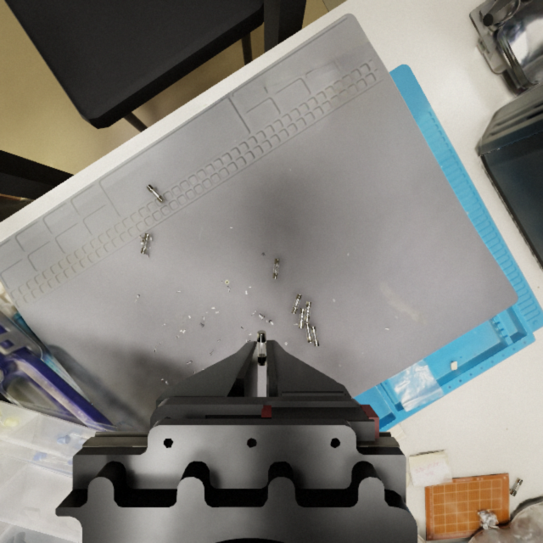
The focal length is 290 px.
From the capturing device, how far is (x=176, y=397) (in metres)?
0.086

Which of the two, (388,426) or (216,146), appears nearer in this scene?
(216,146)

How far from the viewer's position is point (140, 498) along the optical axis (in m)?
0.067

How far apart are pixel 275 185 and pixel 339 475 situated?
23.8 cm

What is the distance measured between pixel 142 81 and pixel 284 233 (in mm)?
516

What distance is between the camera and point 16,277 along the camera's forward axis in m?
0.276

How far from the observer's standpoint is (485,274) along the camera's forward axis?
27.3cm

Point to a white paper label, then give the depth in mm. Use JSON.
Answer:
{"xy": [433, 462], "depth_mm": 304}

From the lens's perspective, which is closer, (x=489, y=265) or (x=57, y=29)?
(x=489, y=265)

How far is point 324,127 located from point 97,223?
229 mm

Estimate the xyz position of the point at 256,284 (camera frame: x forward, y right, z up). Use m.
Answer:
(0.280, -0.014, -0.013)

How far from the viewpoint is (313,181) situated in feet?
0.887

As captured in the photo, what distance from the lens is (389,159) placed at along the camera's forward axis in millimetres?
269

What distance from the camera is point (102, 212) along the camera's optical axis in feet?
0.892

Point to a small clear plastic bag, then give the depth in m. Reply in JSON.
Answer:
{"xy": [412, 390], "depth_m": 0.287}

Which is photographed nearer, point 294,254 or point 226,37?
point 294,254

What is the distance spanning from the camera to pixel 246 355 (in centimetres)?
13.4

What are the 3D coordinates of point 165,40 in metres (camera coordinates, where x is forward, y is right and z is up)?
(0.556, -0.202, 0.443)

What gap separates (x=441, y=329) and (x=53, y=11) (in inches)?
32.93
